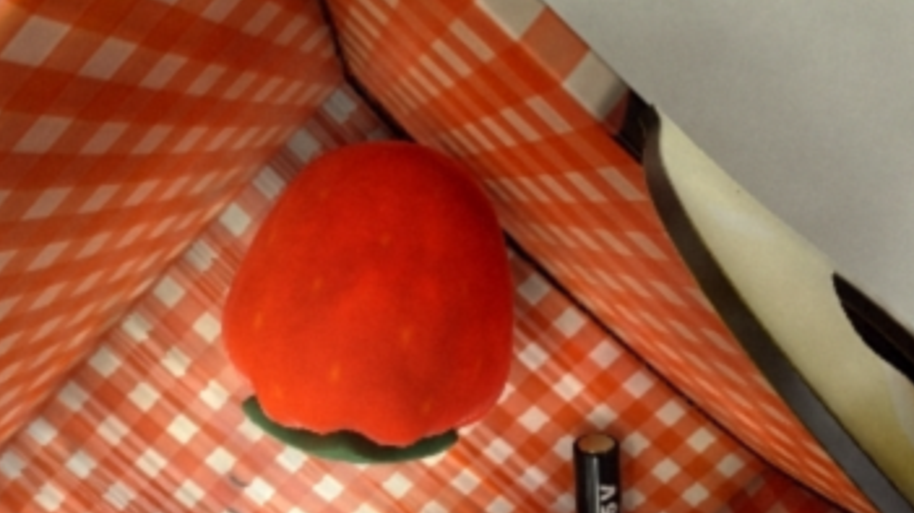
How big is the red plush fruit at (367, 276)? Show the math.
Physical size ≈ 5.0 cm
Endpoints: (367, 143), (367, 462)
Apparent size = 462 − 143 = 319 px
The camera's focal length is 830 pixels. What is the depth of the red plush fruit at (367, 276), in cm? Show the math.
Distance = focal length × physical size / apparent size = 830 × 5.0 / 319 = 13.0 cm
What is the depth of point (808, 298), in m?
0.06
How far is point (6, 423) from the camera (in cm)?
16.0
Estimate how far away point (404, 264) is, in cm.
12.3
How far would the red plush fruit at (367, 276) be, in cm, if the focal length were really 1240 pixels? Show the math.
Distance = focal length × physical size / apparent size = 1240 × 5.0 / 319 = 19.4 cm
